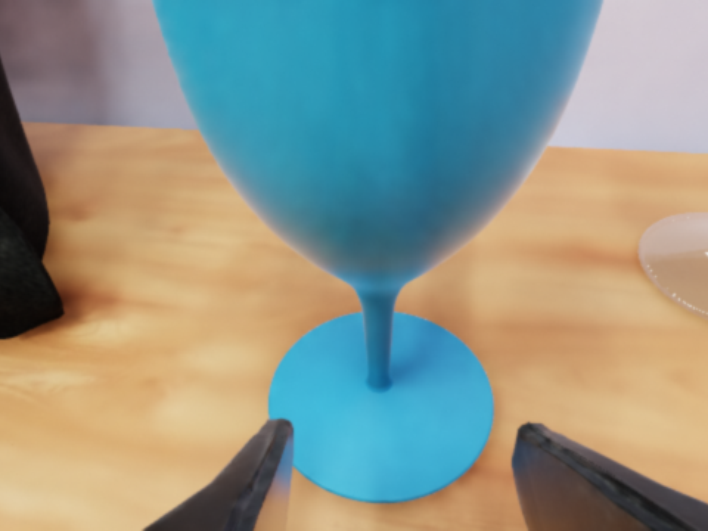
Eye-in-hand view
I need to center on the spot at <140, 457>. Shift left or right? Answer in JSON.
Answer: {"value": "left"}
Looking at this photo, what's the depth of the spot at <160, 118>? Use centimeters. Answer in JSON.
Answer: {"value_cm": 37.0}
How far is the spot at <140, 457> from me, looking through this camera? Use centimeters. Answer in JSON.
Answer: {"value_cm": 18.0}
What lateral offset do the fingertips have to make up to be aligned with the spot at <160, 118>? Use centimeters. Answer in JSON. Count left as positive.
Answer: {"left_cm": 13.0}
